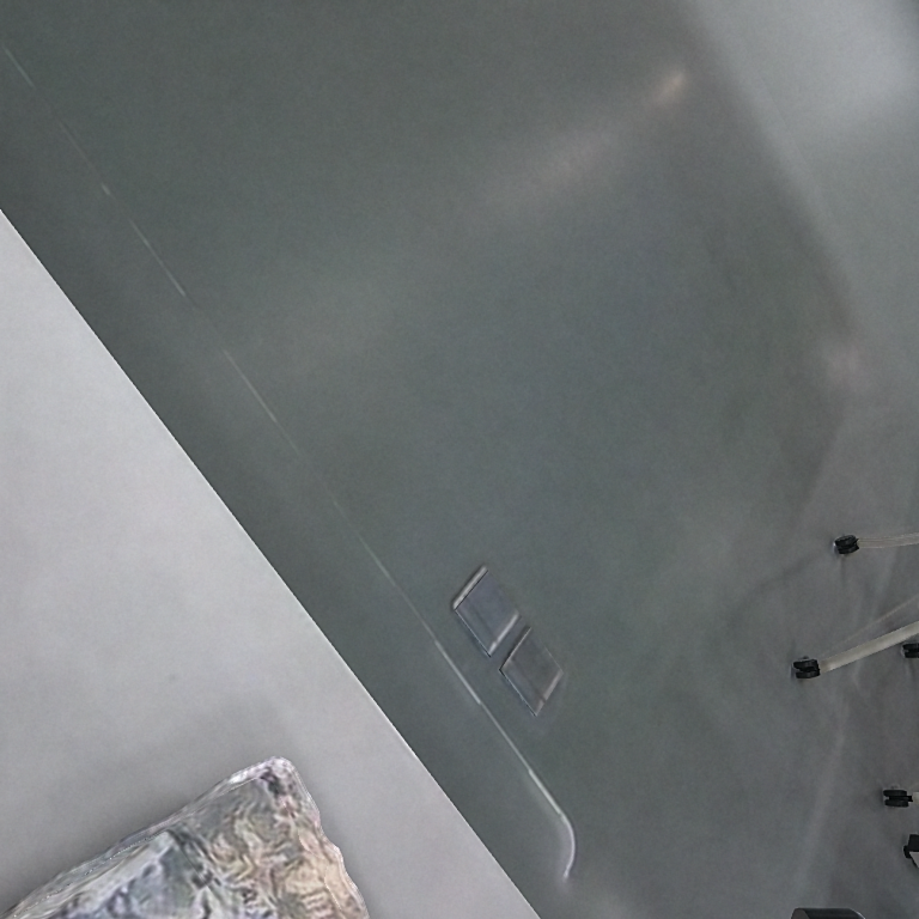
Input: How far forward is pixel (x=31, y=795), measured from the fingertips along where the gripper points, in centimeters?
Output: 13.8
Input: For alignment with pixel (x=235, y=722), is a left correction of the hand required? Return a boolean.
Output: true
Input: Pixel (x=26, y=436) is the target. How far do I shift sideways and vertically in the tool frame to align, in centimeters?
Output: left: 16.6, down: 7.8
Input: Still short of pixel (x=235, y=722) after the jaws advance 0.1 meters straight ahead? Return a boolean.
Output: true
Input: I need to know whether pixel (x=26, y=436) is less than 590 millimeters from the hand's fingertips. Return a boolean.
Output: true
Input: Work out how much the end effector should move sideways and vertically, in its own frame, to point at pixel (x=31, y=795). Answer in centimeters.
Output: left: 14.8, down: 17.5
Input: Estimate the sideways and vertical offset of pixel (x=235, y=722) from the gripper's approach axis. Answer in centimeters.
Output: left: 8.8, down: 19.7
